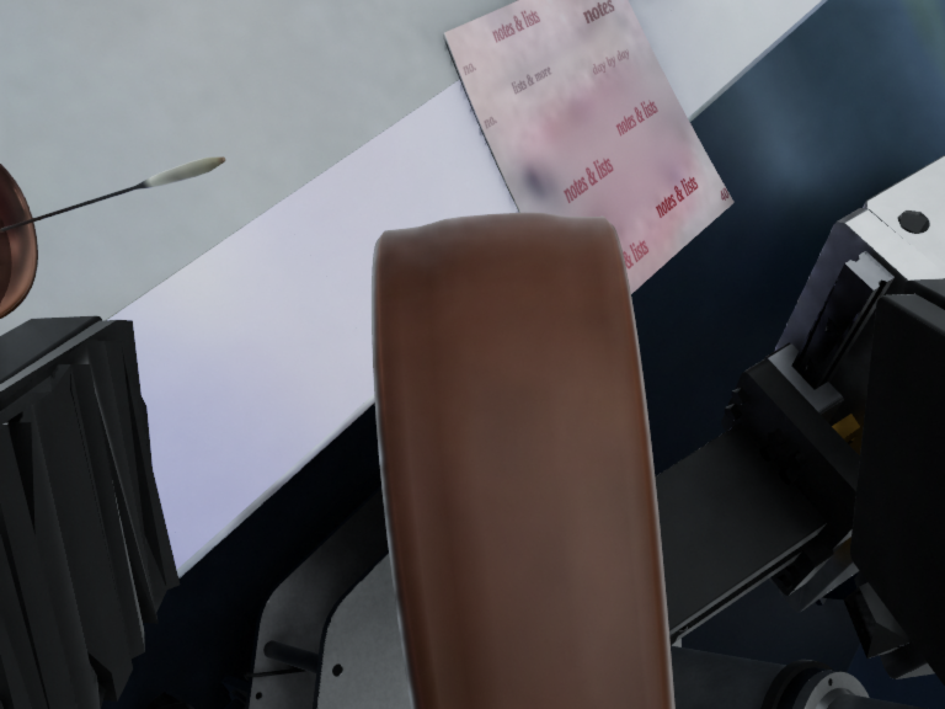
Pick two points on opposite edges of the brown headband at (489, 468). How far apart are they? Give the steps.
True size ≈ 2.7 cm
Edge pixels: (381, 479), (651, 454)
Size in the image = √((651 − 381)² + (479 − 454)²) = 271 px
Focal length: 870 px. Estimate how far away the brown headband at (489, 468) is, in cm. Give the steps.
Distance from the camera = focal length × true size ÷ size in the image = 870 × 2.7 ÷ 271 = 8.7 cm
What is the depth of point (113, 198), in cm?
40.2
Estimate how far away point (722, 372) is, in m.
1.906
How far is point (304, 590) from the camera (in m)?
1.069
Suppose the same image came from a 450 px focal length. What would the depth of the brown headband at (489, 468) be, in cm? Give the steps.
Distance from the camera = focal length × true size ÷ size in the image = 450 × 2.7 ÷ 271 = 4.5 cm
